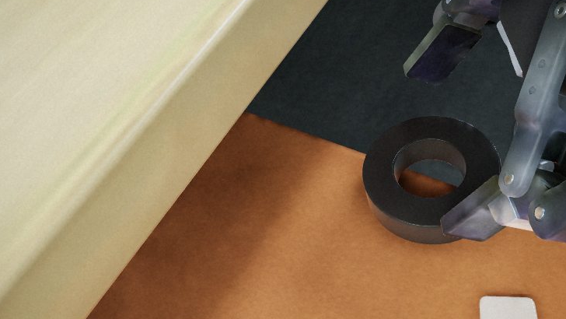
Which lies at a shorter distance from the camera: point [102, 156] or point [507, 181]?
Point [102, 156]
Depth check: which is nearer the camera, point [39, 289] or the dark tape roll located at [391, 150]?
Point [39, 289]
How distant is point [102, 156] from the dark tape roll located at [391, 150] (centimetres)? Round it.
17 centimeters
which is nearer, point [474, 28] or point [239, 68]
Point [239, 68]
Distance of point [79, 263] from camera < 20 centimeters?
Yes
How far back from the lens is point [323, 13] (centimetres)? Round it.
124 centimeters
